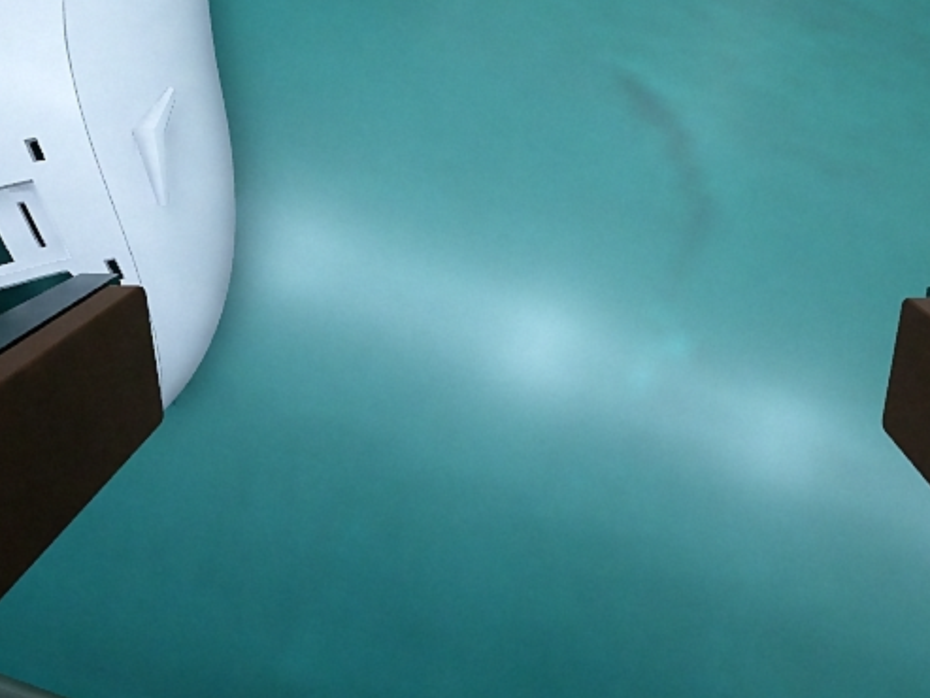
how far from the surface at (336, 623) are the gripper tips right now
Answer in cm. Return JSON. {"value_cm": 9.5}
